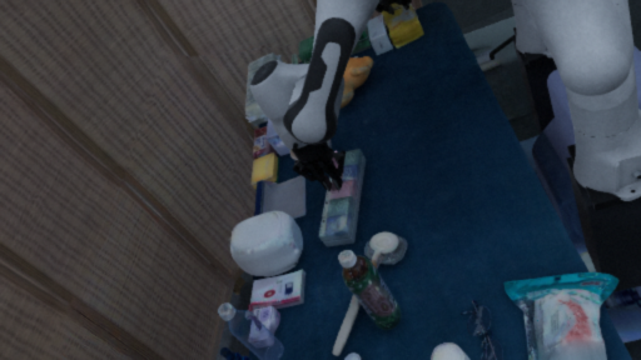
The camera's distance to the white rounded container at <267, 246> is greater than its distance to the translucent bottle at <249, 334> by 163 mm.
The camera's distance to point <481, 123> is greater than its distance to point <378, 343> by 282 mm.
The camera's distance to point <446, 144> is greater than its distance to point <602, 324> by 449 mm.
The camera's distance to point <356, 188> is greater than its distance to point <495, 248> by 251 mm.
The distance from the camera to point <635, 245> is 1168 mm.
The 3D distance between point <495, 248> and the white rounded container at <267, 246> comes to 488 mm.
